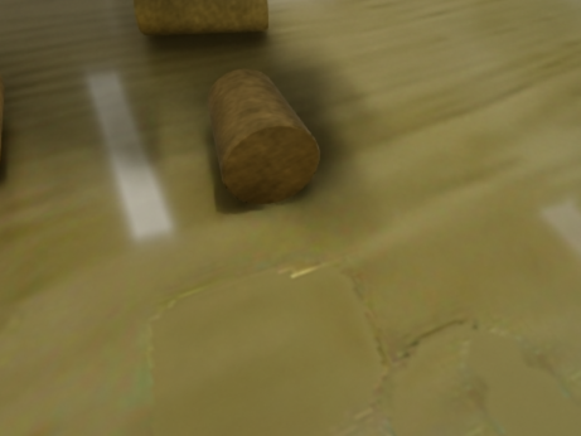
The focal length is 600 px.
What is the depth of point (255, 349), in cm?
11.3
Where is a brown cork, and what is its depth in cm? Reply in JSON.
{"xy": [279, 155], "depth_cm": 13.3}
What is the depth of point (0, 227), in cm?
13.1
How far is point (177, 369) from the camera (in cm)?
10.9
